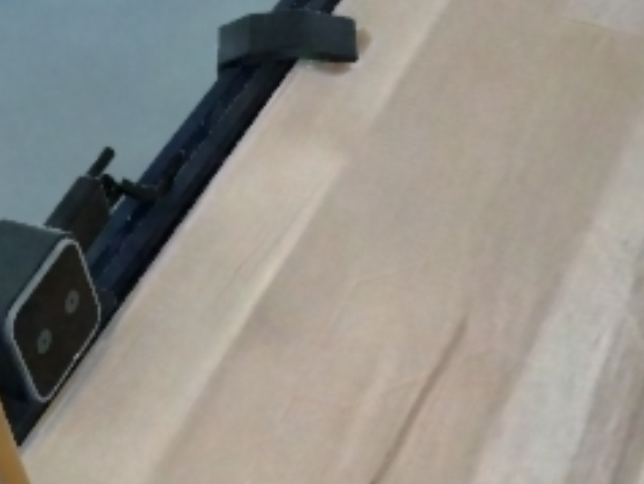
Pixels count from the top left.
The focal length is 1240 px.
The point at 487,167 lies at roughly 0.483 m from the camera.
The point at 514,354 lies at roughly 0.423 m from the camera.
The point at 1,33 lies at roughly 1.889 m from the camera.
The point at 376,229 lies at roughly 0.462 m from the camera.
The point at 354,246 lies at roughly 0.457 m from the camera.
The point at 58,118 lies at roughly 1.759 m from the camera.
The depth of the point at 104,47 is 1.862 m.
